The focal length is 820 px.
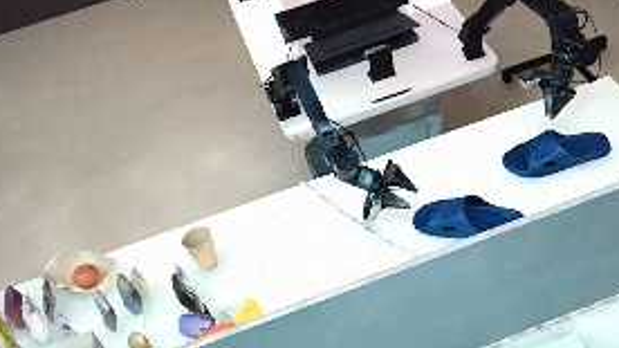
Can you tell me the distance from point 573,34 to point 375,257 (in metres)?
0.72

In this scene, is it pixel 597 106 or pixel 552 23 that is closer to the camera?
pixel 552 23

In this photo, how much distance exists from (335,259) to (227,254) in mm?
289

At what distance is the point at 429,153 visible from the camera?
7.351 feet

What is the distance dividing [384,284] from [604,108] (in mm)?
1033

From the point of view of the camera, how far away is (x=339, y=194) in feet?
7.24

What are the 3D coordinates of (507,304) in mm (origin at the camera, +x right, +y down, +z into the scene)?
(407, 267, 1662)

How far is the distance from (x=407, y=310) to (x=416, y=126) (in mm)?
1210

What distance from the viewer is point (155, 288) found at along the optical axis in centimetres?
210.8

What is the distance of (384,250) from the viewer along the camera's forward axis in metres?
2.02

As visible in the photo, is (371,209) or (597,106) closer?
(371,209)

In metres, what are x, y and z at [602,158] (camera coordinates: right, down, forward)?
(0.758, -0.040, 2.078)

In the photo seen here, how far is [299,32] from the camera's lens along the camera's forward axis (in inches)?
107.00

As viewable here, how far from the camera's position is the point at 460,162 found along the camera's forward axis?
2.19 meters

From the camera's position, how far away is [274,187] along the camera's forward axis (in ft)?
11.20

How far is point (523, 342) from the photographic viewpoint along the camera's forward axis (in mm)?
1738

